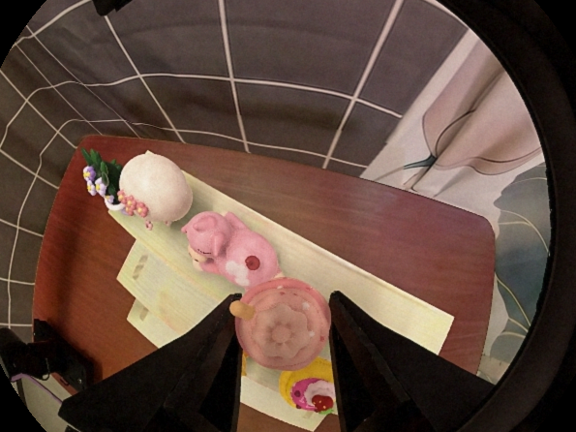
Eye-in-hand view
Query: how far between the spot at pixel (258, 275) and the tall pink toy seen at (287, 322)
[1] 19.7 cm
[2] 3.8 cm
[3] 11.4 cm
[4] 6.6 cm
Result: [4] 6.6 cm
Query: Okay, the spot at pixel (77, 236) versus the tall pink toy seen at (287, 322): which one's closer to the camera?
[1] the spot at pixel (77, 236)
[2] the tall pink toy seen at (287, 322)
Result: [2] the tall pink toy seen at (287, 322)
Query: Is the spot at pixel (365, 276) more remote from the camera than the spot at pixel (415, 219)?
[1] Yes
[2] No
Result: [2] No
